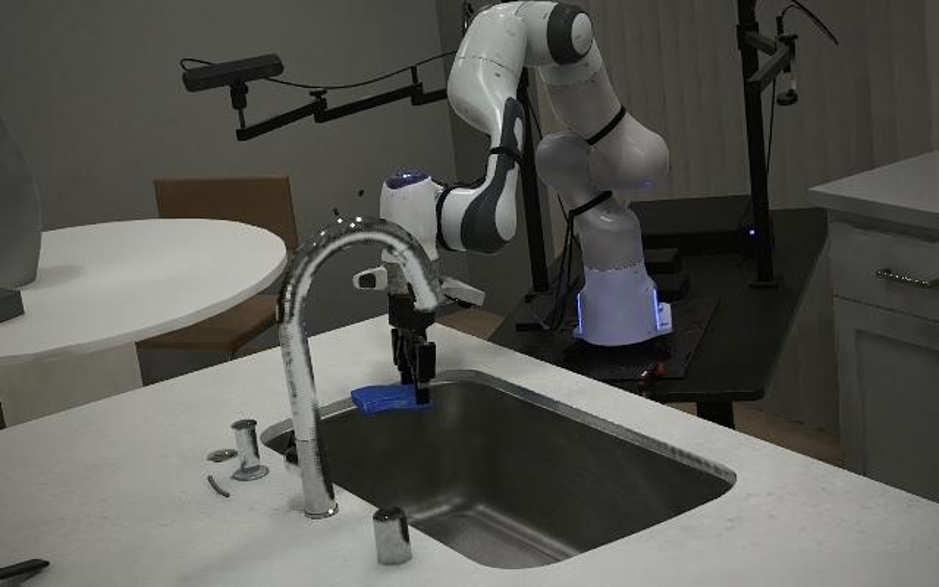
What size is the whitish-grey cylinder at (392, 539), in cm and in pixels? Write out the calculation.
True size ≈ 7.2 cm
Edges: (387, 507), (396, 564)
Size in the image = sqrt((396 - 387)^2 + (564 - 507)^2) = 58 px
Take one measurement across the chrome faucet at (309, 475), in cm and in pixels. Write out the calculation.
True size ≈ 11.2 cm
Edges: (302, 440), (318, 517)
Size in the image = sqrt((318 - 302)^2 + (517 - 440)^2) = 79 px
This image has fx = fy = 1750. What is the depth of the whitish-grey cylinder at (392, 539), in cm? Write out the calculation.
Distance = focal length * true size / size in the image = 1750 * 7.2 / 58 = 217.2 cm
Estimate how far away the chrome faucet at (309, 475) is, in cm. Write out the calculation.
Distance = focal length * true size / size in the image = 1750 * 11.2 / 79 = 248.1 cm
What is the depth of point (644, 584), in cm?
208.0
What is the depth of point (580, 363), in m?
3.252
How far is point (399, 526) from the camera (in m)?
2.199
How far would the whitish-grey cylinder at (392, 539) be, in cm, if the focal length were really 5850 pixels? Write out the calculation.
Distance = focal length * true size / size in the image = 5850 * 7.2 / 58 = 726.2 cm
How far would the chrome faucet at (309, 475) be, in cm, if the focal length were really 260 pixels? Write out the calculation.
Distance = focal length * true size / size in the image = 260 * 11.2 / 79 = 36.9 cm
